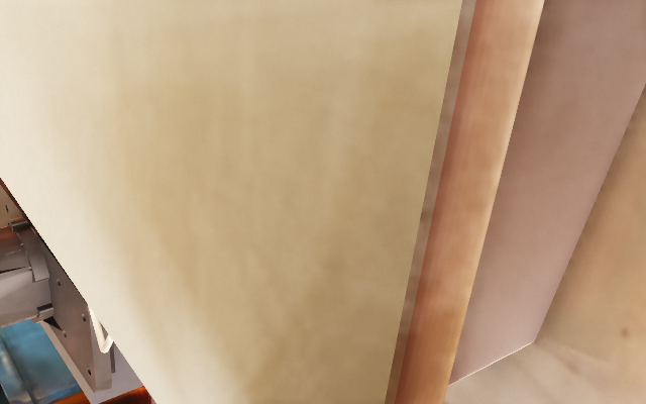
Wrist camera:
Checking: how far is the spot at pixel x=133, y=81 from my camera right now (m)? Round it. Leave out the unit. 0.15
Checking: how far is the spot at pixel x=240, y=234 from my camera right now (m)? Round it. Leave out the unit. 0.13
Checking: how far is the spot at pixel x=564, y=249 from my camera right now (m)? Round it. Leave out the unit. 0.14
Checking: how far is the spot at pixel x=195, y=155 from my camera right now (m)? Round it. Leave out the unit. 0.13
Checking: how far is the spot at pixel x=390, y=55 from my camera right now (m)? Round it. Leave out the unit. 0.09
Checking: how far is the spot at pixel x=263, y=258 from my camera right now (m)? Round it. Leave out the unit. 0.12
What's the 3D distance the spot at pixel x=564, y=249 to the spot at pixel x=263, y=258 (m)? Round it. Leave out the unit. 0.06
